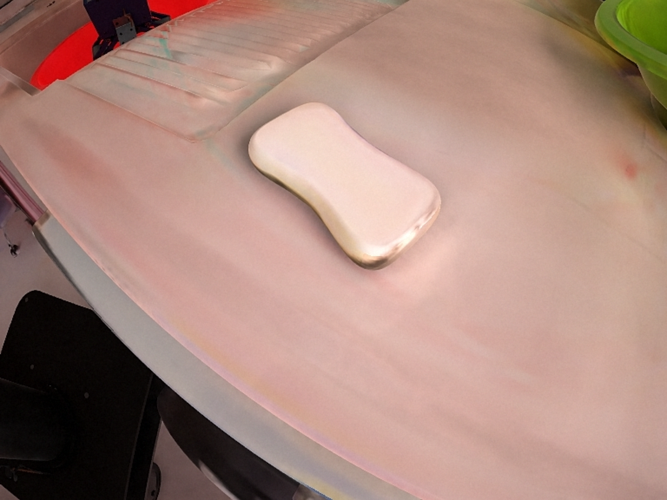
- Next, the distance between the white bar soap seen at column 378, row 217 and the spot at column 101, row 474. Give it in centimetres.
- Approximately 75 centimetres.
- Camera distance of the white bar soap seen at column 378, row 217 (centimetres)?
- Looks like 13 centimetres.
- What's the z-distance of the spot at column 101, row 474 from the camera (centimetres)?
- It's about 48 centimetres away.
- camera distance: the spot at column 433, row 215 less than the spot at column 79, row 430?
- Yes
- Estimate the camera's range to the spot at column 297, row 194. Give it in centimetres.
- Roughly 15 centimetres from the viewpoint.
- Range to the spot at column 123, row 446 (centimetres)?
- It's 51 centimetres away.
